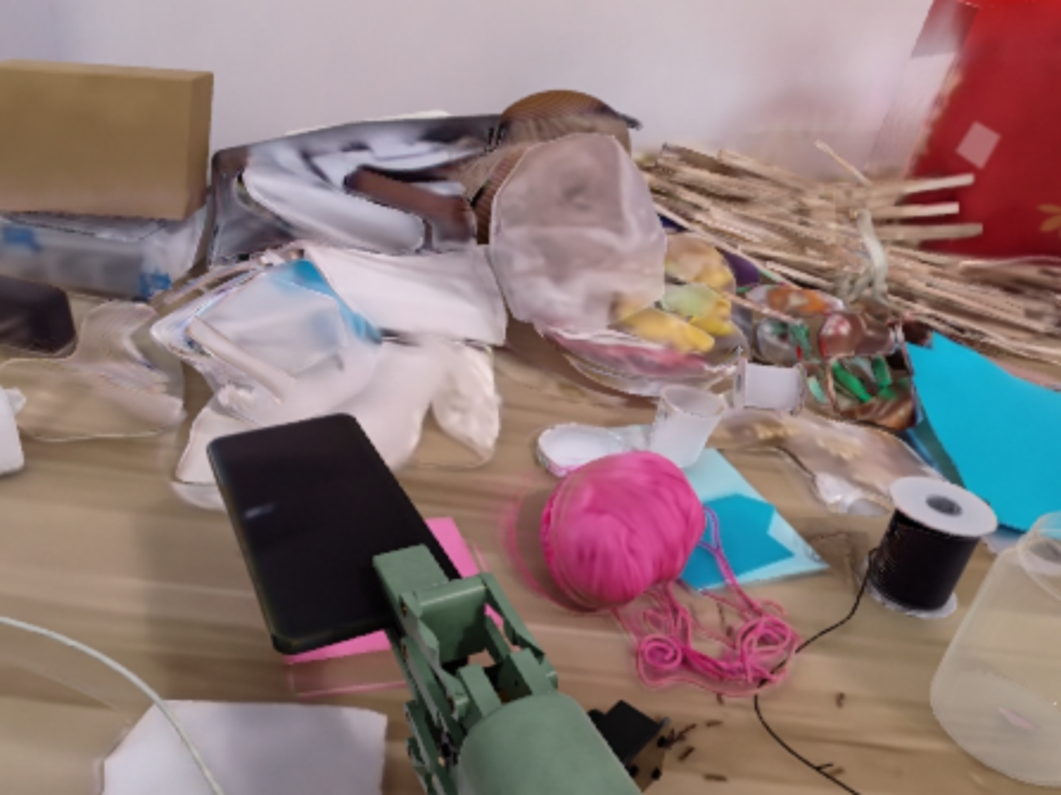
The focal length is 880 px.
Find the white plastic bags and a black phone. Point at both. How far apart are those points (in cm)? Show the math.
White plastic bags: at (388, 312), depth ≈ 68.6 cm
Black phone: at (319, 523), depth ≈ 39.3 cm
Offset across the image ≈ 13.9 cm
Depth offset = 68.6 - 39.3 = 29.3 cm
Total distance = √(offset across the image² + depth offset²) = √(13.9² + 29.3²) = 32.4 cm
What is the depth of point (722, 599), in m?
0.52
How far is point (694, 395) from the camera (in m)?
0.65
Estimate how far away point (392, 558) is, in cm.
35.3
